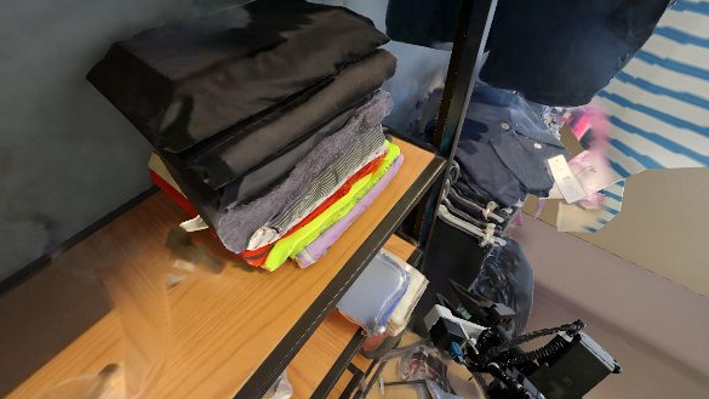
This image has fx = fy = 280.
### Does the folded white patterned garment near [259, 238] appear deeper in the image than the plastic bag near [445, 398]?
Nope.

### Does the folded black trousers near [218, 86] appear deeper in the image than the folded lime garment near [284, 248]?
Nope.

### Does point [313, 346] appear deeper in the image than the folded grey garment near [227, 229]?
Yep.

### Does the dark navy garment near [493, 142] appear deeper in the image than the folded striped garment near [375, 138]?
Yep.

### Does point [318, 355] appear deeper in the image than point [595, 369]?
Yep.

### Does point [375, 40] appear deeper in the image than point [302, 72]?
Yep.

